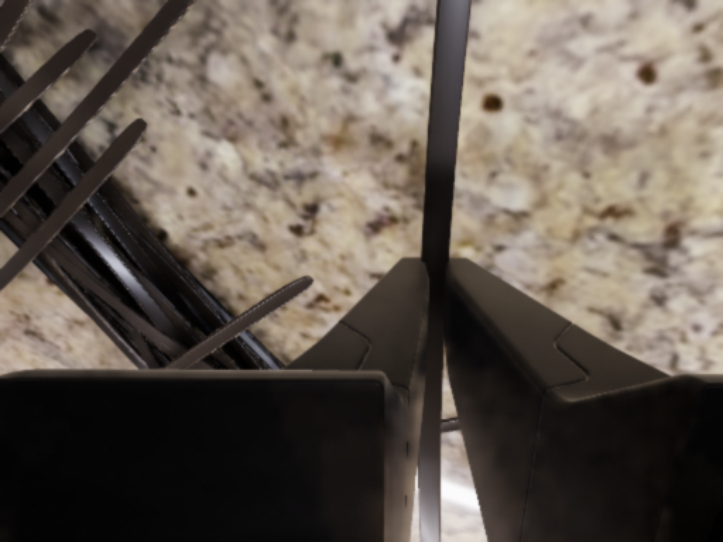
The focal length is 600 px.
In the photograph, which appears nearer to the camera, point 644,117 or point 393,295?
point 393,295

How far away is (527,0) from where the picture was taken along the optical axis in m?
0.128

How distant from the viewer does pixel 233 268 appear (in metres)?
0.184

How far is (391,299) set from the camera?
8.4 cm

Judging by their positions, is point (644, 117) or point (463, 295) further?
point (644, 117)

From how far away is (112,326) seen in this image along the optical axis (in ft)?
0.640

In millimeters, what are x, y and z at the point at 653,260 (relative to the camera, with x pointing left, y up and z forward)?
(-74, 3, 151)

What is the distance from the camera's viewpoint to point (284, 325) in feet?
0.627

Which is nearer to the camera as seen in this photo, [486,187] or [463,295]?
[463,295]

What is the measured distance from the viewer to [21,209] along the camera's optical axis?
17.6cm

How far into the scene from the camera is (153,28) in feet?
0.469

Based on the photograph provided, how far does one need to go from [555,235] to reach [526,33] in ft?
0.165

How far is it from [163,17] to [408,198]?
74mm

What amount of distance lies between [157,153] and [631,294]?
13.5 cm

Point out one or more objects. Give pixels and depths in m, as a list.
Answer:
- zip tie [123,75]: 0.149 m

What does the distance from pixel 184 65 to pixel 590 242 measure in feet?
0.373

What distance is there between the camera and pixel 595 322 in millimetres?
164

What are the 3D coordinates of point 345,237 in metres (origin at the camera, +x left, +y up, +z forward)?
(0.005, 0.009, 0.169)
